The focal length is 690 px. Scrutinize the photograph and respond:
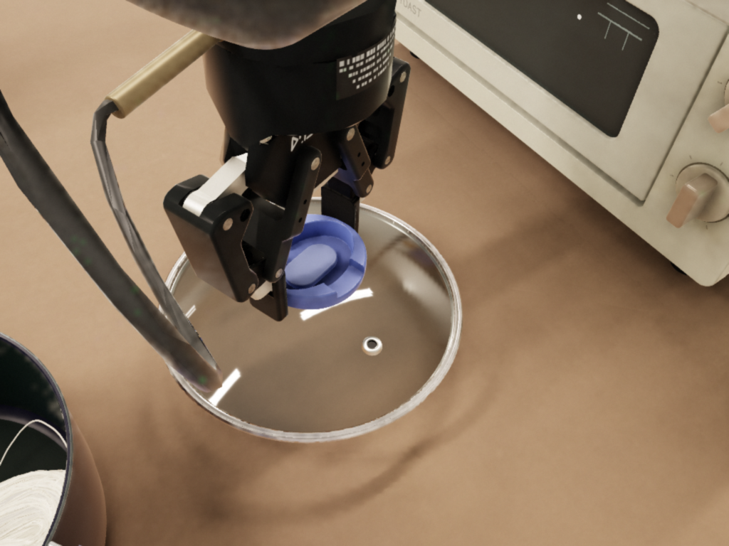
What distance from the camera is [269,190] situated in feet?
0.939

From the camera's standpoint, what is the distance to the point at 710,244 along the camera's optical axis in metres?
0.419

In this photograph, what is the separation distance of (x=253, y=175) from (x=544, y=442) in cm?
22.8

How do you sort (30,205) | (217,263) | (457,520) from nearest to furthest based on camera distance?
(217,263) → (457,520) → (30,205)

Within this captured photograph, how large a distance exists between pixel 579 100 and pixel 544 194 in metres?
0.080

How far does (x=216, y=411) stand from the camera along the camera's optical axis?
1.141 feet

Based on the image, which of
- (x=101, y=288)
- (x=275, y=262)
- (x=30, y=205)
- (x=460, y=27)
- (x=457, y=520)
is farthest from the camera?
(x=460, y=27)

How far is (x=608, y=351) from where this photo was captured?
431 millimetres

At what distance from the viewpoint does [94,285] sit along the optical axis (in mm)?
440

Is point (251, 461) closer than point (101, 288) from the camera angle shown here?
No

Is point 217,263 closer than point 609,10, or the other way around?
point 217,263

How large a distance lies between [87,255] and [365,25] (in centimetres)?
17.3

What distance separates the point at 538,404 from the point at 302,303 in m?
0.156

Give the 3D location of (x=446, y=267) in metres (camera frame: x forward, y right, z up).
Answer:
(0.416, 0.049, 0.003)

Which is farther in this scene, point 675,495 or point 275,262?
point 675,495

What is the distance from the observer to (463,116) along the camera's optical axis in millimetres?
572

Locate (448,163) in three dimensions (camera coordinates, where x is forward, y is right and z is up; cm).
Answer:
(53.3, 6.5, 8.4)

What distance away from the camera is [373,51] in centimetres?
24.7

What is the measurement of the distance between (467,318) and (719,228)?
0.516 ft

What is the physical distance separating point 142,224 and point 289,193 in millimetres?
216

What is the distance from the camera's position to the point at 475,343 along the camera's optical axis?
429mm

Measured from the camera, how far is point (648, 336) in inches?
17.32

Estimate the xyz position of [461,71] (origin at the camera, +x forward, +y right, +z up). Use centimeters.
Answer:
(54.4, 7.6, 15.8)
